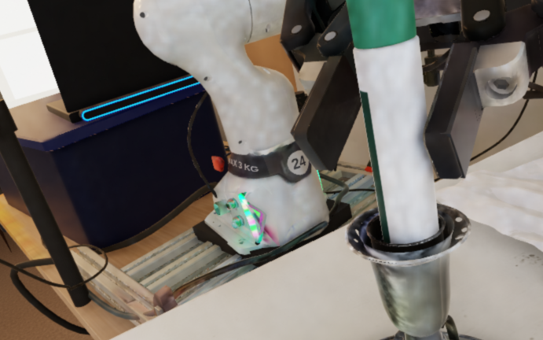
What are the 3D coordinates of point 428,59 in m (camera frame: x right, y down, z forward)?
(0.277, -0.194, 0.819)

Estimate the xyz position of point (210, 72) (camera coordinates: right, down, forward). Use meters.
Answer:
(-0.077, -0.123, 0.583)

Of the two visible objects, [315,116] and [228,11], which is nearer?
[315,116]

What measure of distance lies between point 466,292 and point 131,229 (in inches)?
30.89

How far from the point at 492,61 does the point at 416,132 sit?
0.031m

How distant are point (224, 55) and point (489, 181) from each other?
14.07 inches

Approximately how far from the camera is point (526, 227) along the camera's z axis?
0.260 meters

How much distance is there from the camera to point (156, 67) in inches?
36.23

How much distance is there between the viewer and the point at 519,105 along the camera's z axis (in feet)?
3.949

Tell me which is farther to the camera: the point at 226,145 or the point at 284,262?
the point at 226,145

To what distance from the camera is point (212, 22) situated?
549mm

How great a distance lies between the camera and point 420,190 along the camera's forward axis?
0.443 feet

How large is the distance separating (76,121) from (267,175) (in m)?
0.431

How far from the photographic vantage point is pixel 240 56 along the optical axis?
0.578 metres

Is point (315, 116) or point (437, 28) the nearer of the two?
point (315, 116)

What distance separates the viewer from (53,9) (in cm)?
77.0

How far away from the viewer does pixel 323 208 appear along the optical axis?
2.268 feet
